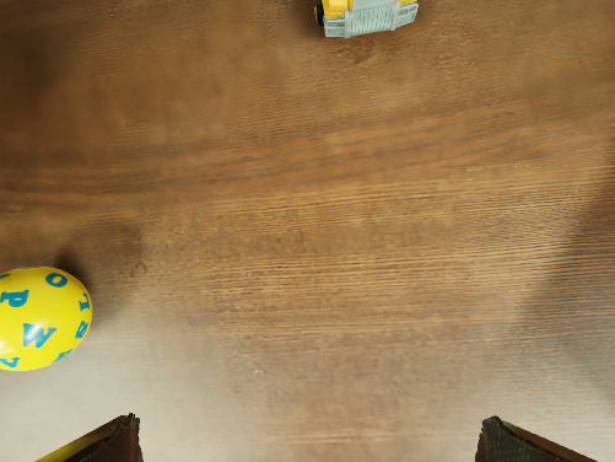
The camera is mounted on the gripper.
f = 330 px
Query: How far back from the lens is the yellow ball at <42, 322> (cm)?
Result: 18.1 centimetres.
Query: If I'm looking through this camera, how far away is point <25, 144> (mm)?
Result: Its depth is about 244 millimetres.
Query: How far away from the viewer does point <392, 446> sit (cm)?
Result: Roughly 21.6 centimetres.
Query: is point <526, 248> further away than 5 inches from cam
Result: yes
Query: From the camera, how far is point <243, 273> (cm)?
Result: Around 22.8 centimetres.
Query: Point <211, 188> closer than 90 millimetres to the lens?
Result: no
